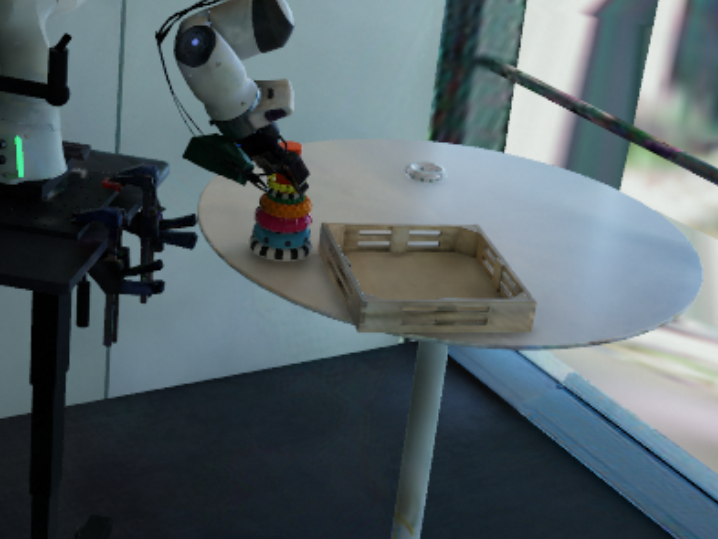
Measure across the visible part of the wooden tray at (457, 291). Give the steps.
Physical size ~ 30.2 cm
Edge pixels: (331, 277), (518, 277)
Size in pixels = 518 - 331 = 187 px
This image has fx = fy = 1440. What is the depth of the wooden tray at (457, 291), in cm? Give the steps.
Distance = focal length * physical size / size in pixels = 1440 * 30.2 / 187 = 232.6 cm
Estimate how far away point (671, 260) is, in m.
2.593
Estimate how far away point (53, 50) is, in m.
2.036
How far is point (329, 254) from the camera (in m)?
2.376
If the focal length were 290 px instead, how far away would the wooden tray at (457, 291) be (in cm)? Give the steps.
Distance = focal length * physical size / size in pixels = 290 * 30.2 / 187 = 46.8 cm
